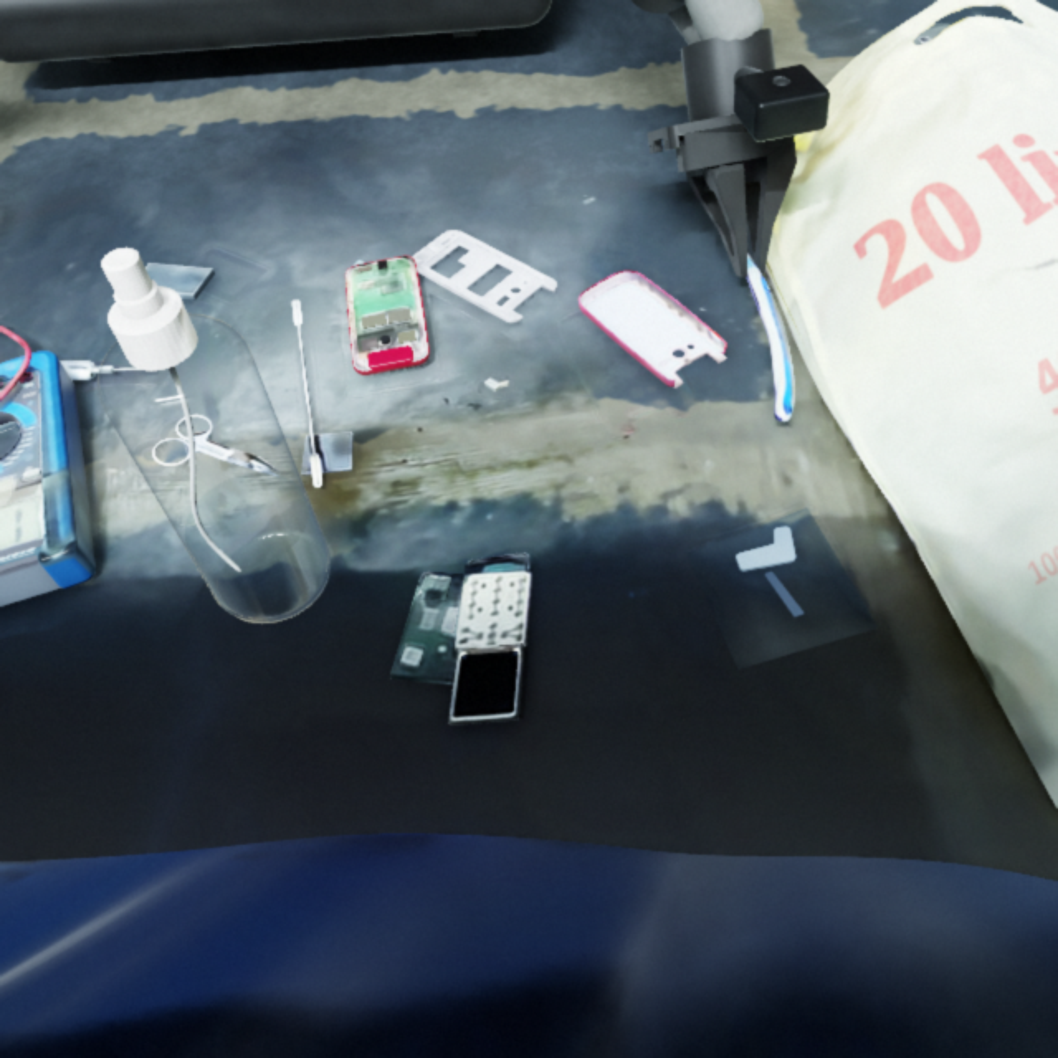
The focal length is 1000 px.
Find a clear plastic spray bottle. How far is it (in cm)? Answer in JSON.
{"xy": [197, 455], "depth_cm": 44.3}
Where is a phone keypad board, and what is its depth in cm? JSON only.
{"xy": [490, 614], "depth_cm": 54.7}
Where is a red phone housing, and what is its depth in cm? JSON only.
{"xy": [397, 346], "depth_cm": 66.9}
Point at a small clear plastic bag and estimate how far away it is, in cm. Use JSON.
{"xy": [759, 599], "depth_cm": 53.4}
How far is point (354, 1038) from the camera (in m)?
0.30
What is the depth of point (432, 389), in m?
0.66
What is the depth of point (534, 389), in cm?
65.1
